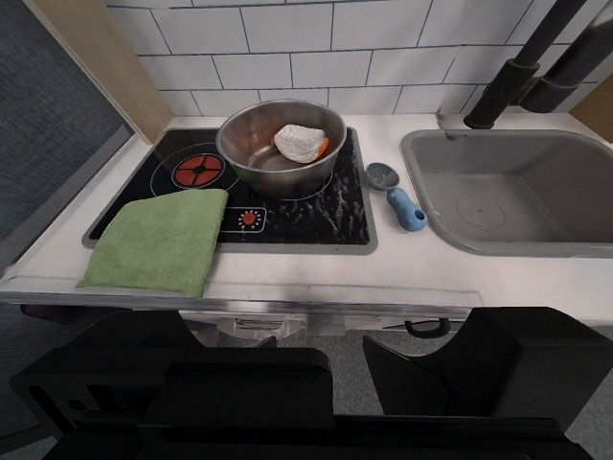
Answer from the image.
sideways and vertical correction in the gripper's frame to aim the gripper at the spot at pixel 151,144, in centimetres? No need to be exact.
left: 23, up: 16
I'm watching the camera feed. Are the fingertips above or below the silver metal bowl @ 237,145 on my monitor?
Below.
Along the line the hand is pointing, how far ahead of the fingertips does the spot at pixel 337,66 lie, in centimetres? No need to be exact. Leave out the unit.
18
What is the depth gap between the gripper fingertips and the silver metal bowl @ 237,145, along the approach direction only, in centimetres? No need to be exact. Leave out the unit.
11
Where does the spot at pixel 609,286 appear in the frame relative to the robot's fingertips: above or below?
Above.
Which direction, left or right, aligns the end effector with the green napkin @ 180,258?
left
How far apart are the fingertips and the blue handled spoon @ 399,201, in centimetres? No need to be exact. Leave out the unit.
14
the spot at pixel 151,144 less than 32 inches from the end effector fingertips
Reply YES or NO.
YES.
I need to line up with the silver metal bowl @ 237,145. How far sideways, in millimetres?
left: 89
